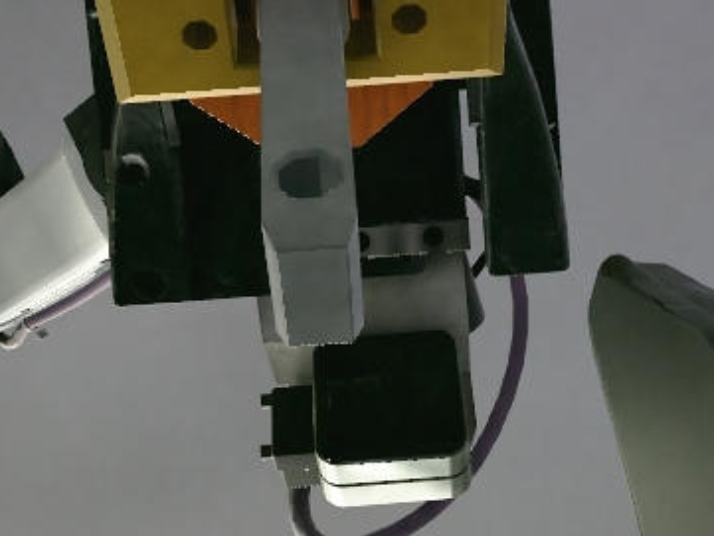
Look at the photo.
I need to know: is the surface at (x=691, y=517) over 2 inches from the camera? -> Yes
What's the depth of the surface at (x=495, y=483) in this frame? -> Around 42.8 inches.
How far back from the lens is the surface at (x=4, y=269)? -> That's 22.4 inches.
